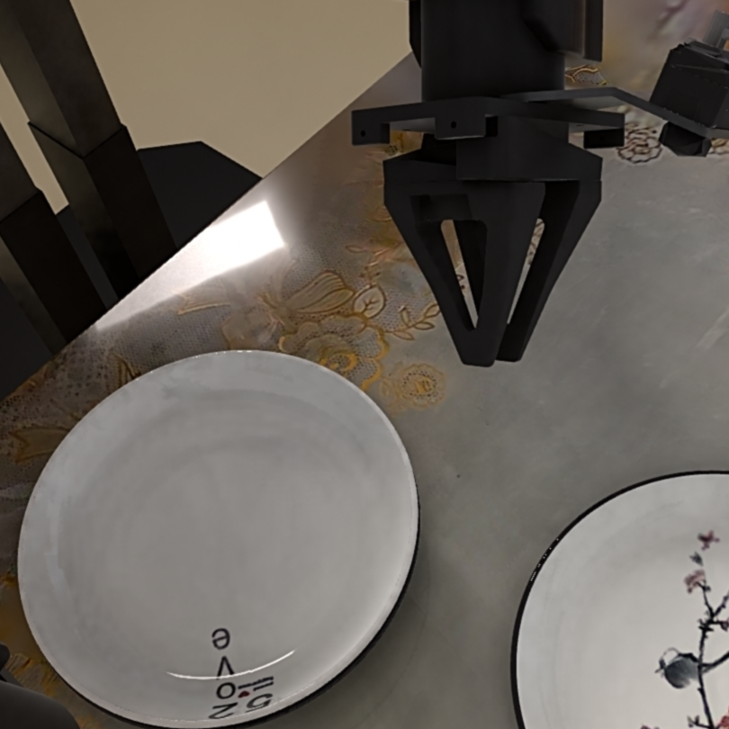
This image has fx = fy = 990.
The white plate at pixel (169, 537) has a depth from the camera of 46.9cm.
The distance between the camera and point (571, 129) comes out to 40.9cm.
The depth of point (131, 530) is 47.3cm.
